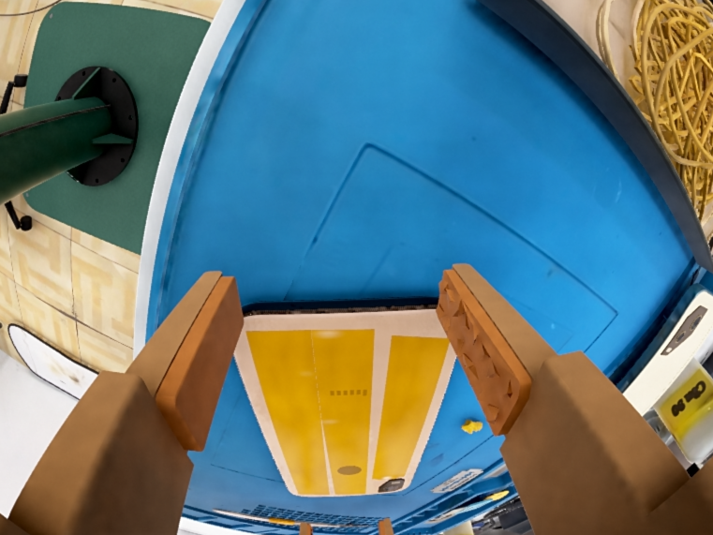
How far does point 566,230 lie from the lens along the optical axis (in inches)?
3.57

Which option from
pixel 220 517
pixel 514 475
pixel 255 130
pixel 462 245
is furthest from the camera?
pixel 220 517

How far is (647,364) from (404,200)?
0.517ft

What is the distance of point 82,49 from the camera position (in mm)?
359

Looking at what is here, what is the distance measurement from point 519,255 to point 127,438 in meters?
0.11

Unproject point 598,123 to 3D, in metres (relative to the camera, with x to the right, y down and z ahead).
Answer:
(0.074, -0.044, 0.072)

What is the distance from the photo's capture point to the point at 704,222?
8.0 centimetres

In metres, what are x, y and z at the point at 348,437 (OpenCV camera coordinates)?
(-0.004, 0.073, 0.126)

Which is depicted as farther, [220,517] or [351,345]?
[220,517]

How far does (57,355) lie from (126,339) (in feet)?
1.89

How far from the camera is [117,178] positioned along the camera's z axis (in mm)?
509

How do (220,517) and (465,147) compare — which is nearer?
(465,147)

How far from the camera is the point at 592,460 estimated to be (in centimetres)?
2.3

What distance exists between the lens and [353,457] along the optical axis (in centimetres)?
13.8

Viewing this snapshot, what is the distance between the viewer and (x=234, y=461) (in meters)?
0.15

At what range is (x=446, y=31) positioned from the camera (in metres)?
0.06

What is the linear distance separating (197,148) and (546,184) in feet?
0.32
